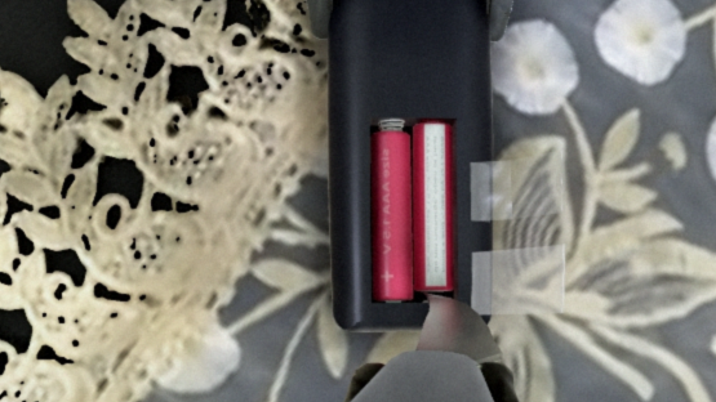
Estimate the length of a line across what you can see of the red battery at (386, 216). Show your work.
Real span ≈ 1.0 cm
Edges: (371, 217), (411, 216)
Span in the image = √((411 - 371)² + (217 - 216)²) = 40 px
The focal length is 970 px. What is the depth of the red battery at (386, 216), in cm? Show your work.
Depth = focal length · real span / span in the image = 970 · 1.0 / 40 = 24.2 cm
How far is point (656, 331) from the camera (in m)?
0.27
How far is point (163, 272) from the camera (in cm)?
26.0
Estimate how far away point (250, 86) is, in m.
0.26
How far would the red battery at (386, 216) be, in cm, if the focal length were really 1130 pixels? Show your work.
Depth = focal length · real span / span in the image = 1130 · 1.0 / 40 = 28.2 cm
